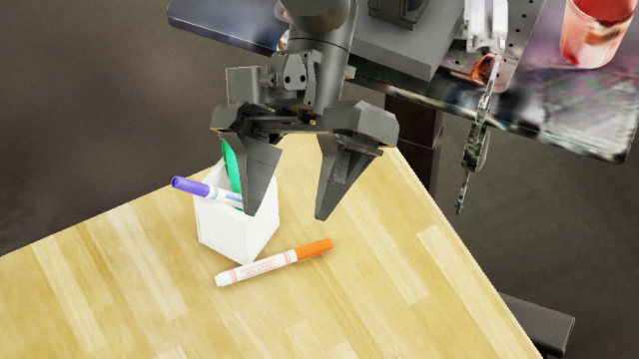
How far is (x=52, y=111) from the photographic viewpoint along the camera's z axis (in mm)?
2757

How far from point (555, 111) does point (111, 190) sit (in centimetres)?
108.0

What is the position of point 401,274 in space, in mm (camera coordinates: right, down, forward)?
(91, 106, 1677)

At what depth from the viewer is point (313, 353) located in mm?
1621

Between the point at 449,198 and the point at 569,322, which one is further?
the point at 449,198

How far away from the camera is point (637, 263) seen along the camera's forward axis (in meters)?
2.57

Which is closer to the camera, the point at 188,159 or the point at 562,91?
the point at 562,91

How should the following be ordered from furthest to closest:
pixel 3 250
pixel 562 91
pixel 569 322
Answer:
pixel 3 250 → pixel 569 322 → pixel 562 91

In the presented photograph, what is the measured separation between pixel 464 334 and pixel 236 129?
16.18 inches

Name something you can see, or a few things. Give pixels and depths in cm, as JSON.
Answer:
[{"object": "marker", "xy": [252, 270], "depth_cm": 166.5}]

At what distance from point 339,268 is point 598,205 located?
3.487ft

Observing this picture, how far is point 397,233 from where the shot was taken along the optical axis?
170.7cm

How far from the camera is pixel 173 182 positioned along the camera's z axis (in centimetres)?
157.9

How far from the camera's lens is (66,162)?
106.00 inches

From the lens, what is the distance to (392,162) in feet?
5.79

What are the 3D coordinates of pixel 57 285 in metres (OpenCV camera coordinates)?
(-0.290, 0.118, 1.670)

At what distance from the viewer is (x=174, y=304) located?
165.6 cm

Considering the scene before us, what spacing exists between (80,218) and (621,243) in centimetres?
93.5
